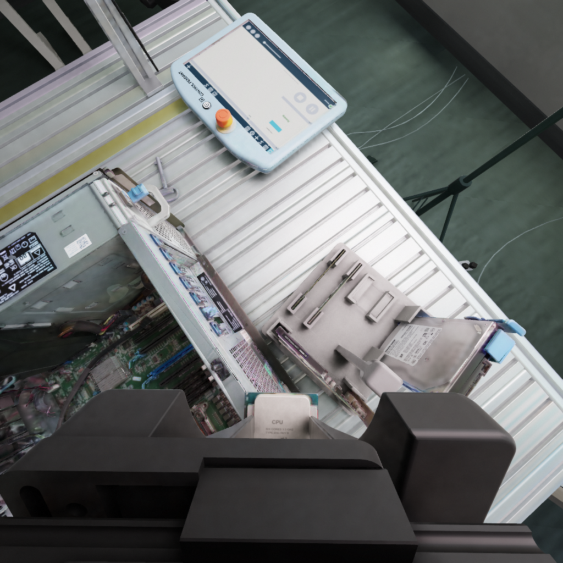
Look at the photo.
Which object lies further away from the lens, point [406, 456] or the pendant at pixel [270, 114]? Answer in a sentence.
The pendant at pixel [270, 114], it's more distant.
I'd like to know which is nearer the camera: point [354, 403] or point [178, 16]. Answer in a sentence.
Point [354, 403] is in front.
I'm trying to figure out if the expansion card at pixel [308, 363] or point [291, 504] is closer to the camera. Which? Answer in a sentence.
That would be point [291, 504].
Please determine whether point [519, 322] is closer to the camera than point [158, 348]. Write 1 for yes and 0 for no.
0
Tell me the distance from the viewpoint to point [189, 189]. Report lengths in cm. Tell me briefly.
Roughly 39.5 cm.
